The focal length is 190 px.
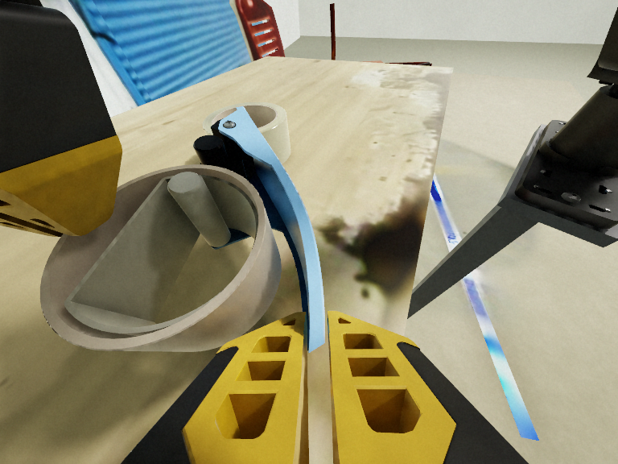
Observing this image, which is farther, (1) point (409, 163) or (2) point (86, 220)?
(1) point (409, 163)

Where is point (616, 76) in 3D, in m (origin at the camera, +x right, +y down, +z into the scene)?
(0.271, -0.136, 0.170)

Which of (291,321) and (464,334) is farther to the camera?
(464,334)

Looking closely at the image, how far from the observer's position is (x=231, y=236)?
13.9 centimetres

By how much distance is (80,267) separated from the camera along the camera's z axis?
0.264 feet

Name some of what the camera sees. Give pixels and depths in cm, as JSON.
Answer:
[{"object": "blue tape dispenser", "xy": [176, 211], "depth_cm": 10.9}, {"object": "red plastic chair", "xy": [261, 11], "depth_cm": 114.1}]

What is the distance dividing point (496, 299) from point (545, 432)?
42.3 centimetres

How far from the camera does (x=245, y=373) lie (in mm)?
51

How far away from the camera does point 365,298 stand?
0.144 meters

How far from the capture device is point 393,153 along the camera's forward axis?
26.4cm

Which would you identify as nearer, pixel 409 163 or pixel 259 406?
pixel 259 406

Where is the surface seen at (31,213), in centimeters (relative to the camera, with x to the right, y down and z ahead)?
(-8.7, -0.6, 6.1)

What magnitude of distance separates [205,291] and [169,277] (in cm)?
4.6

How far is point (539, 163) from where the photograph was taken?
209 mm

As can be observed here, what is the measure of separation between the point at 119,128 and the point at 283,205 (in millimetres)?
430

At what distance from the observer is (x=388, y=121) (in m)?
0.326

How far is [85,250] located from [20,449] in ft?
0.398

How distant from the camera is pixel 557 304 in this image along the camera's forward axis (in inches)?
32.63
